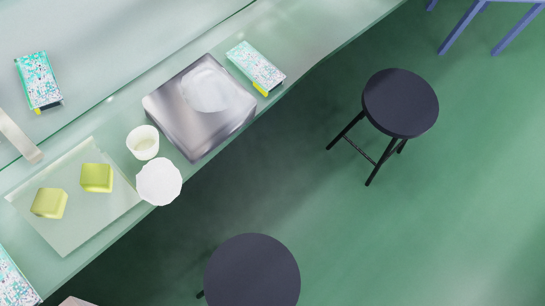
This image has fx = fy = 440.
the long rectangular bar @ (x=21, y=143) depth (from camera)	96.8 cm
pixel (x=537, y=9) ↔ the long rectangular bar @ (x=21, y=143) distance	218.5 cm
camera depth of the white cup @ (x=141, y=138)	102.6 cm
